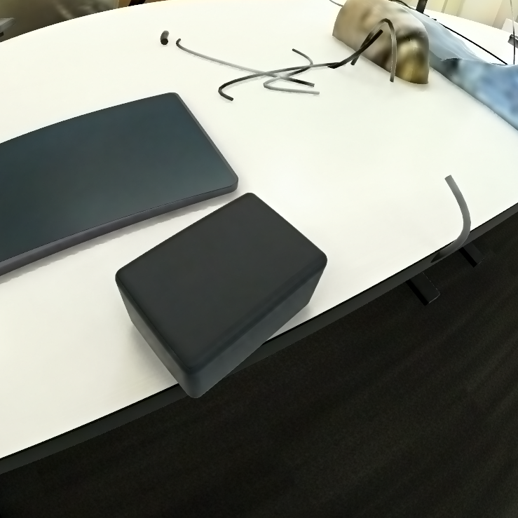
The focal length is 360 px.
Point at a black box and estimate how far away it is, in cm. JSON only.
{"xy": [214, 305], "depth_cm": 15.5}
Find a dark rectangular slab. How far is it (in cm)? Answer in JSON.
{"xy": [107, 164], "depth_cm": 26.3}
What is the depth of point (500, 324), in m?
1.11
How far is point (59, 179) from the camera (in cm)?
25.2
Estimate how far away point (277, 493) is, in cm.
79.4
